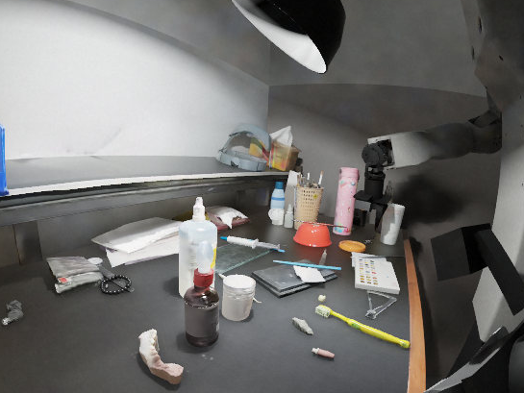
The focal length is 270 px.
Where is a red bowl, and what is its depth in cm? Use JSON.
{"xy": [304, 235], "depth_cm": 71.7}
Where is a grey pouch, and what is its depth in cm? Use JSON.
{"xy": [74, 278], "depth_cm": 38.9}
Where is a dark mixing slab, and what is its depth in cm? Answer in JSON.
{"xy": [289, 281], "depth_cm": 46.2}
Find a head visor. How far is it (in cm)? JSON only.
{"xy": [258, 166], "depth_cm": 83.7}
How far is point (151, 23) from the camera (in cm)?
63.8
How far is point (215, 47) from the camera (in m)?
0.90
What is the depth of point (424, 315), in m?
0.98
